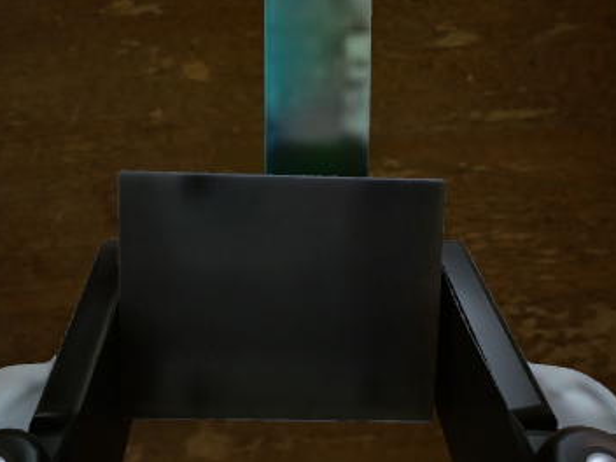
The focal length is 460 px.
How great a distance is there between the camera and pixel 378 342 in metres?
0.08

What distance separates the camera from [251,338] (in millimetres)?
74

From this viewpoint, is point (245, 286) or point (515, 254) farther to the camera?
point (515, 254)

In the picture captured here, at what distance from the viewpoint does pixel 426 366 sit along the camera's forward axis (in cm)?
7.8

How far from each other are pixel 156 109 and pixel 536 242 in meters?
0.16

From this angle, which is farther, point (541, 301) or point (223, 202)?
point (541, 301)

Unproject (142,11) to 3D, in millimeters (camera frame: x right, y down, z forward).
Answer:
(-68, -90, 185)

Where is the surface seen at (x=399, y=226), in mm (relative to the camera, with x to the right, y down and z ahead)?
(14, -1, 75)

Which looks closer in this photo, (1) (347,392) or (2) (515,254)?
(1) (347,392)

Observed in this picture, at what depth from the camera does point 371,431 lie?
0.647 ft

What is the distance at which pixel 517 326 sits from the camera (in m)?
0.20

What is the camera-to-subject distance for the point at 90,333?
0.217 feet

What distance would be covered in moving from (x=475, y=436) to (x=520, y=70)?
6.53 inches

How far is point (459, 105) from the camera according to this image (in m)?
0.19

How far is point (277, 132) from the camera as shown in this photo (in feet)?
0.28

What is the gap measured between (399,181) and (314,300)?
0.02 m

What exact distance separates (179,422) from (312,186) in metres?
0.16

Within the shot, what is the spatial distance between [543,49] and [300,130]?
15.4cm

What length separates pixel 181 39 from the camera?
7.34 inches

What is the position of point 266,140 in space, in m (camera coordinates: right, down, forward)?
(-0.008, -0.016, 0.084)

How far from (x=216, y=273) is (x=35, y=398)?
31mm
